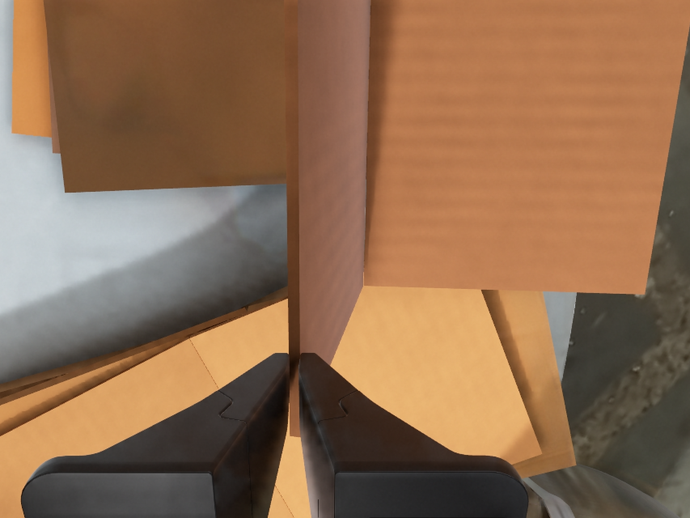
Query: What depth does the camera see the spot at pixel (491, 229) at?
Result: 0.275 metres
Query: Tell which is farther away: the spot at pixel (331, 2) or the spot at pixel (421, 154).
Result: The spot at pixel (421, 154)
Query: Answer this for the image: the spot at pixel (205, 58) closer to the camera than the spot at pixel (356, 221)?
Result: No
